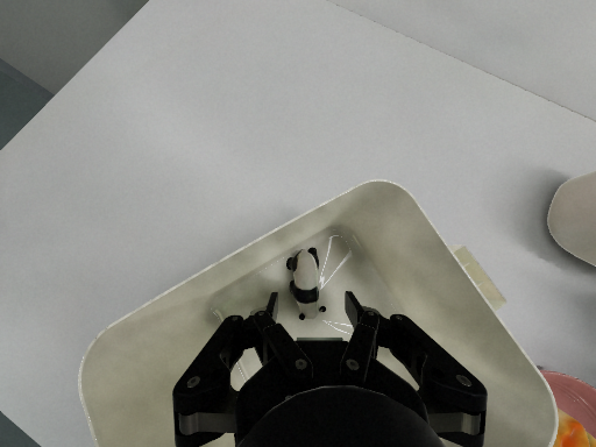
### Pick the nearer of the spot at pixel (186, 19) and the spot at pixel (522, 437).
spot at pixel (522, 437)

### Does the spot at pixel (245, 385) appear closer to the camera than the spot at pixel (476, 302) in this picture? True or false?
True

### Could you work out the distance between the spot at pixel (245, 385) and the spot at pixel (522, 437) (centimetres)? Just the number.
17.3

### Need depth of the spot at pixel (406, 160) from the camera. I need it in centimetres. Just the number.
27.5

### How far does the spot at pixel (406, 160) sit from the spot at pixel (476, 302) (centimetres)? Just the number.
22.6

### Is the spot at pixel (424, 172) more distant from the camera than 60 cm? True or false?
False

